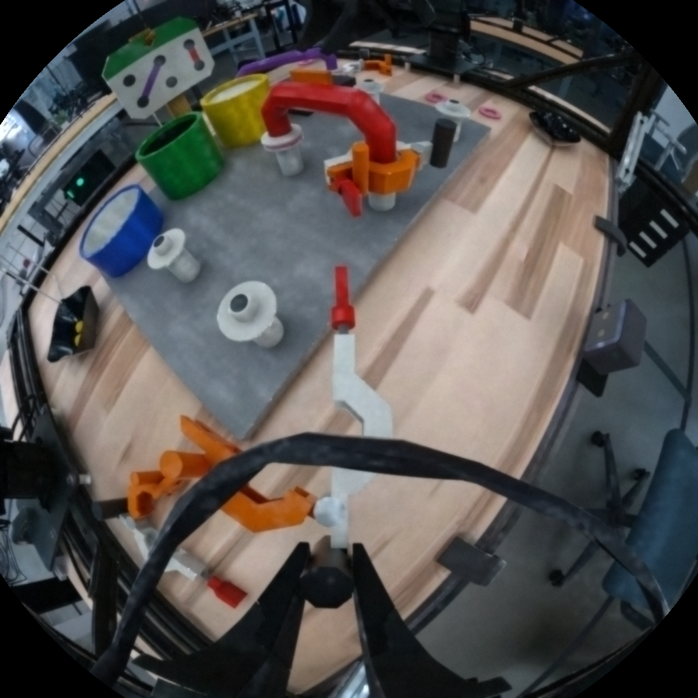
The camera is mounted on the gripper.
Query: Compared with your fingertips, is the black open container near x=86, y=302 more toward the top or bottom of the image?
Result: The black open container near x=86, y=302 is nearer the top of the image than the fingertips.
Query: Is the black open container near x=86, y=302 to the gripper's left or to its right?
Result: For the black open container near x=86, y=302, it's left.
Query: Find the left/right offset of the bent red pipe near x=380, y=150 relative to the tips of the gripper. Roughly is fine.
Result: Close to 3cm right.
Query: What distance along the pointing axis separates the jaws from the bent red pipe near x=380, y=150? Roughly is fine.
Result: 13cm along the approach axis.
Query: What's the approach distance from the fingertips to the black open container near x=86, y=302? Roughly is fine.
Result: 16cm or so.
